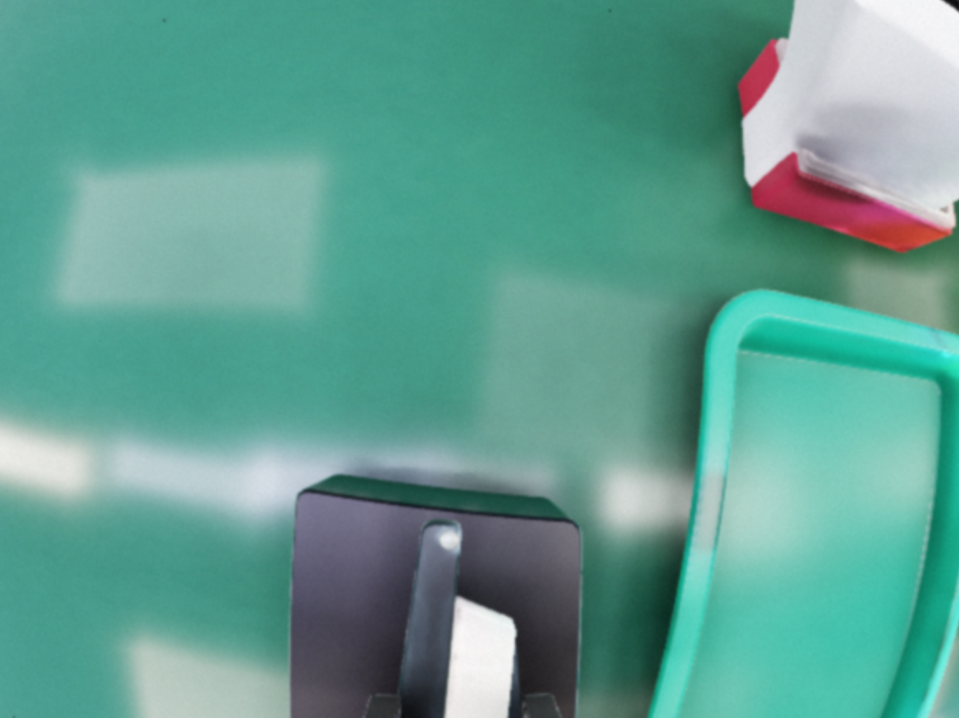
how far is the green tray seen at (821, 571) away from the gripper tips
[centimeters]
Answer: approximately 18.9 cm
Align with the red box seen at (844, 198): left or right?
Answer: right
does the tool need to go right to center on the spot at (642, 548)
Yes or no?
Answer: yes
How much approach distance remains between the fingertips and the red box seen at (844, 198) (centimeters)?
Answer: approximately 4.9 cm
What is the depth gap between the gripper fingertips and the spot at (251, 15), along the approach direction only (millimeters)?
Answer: approximately 95 mm
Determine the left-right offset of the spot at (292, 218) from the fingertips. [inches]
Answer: left by 2.9 in
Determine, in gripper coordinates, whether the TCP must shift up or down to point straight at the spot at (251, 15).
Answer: up
